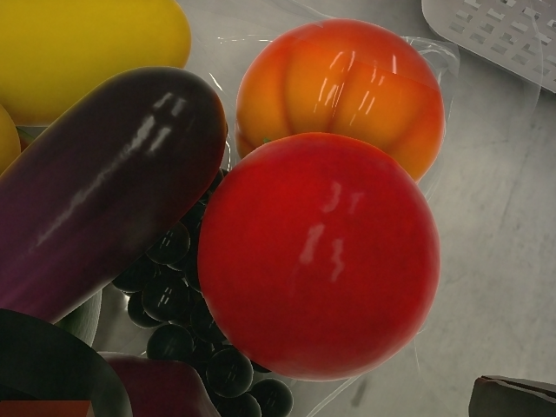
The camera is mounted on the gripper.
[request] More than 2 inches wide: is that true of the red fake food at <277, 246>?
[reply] yes
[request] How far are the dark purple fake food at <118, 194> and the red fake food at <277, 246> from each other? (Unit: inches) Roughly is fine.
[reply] 2 inches
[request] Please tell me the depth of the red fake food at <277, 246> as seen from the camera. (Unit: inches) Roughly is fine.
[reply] 6 inches
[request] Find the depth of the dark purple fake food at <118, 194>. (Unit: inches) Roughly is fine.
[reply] 7 inches
